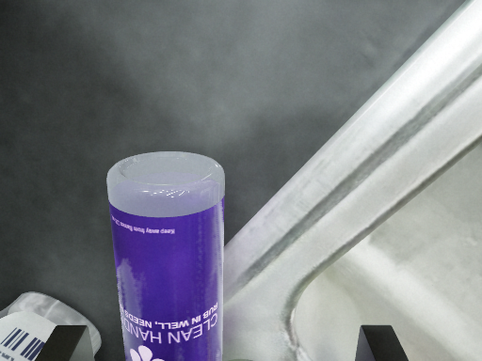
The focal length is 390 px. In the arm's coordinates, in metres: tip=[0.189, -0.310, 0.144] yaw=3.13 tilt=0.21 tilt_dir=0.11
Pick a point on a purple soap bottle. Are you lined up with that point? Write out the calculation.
Purple soap bottle: pixel (184, 277)
Where the gripper would land: (271, 189)
Offset right in the image ≈ -0.028 m
Offset up in the image ≈ -0.019 m
Image right, in the arm's axes = (cos(yaw), sin(yaw)) = (cos(3.13), sin(3.13)) = (-1.000, 0.012)
Image up, in the arm's axes = (-sin(yaw), cos(yaw)) = (-0.012, -1.000)
Move = offset right * image right + offset up * image up = -0.028 * (-1.000, 0.012) + (-0.019) * (-0.012, -1.000) = (0.028, 0.019) m
Target = tip + move = (0.189, -0.310) + (0.028, 0.019) = (0.217, -0.291) m
Distance to move = sqrt(0.028^2 + 0.019^2) = 0.034 m
Lined up (within 0.02 m)? 0.034 >= 0.02, so no
